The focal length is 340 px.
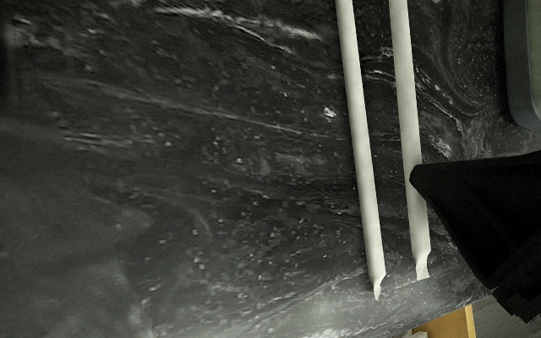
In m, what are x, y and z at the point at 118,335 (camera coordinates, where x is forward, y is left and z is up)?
(0.162, 0.071, -0.079)

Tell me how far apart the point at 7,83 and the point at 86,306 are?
0.105 m

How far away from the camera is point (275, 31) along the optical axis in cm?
21.6

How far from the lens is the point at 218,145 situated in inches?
7.58

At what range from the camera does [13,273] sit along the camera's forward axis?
146mm

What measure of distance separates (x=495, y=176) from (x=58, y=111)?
0.695 ft

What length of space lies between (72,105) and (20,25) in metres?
0.040

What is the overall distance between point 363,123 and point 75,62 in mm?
169

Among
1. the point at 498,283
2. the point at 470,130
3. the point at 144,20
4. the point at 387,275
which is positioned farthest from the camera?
the point at 470,130

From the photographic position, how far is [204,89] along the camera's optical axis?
192 mm

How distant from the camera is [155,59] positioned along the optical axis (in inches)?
7.12

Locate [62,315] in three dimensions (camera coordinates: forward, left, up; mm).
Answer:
(153, 92, -65)

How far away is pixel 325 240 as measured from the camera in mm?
219

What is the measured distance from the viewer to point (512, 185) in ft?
0.538

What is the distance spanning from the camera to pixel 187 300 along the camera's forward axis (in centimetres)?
17.7

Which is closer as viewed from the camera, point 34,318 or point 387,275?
point 34,318
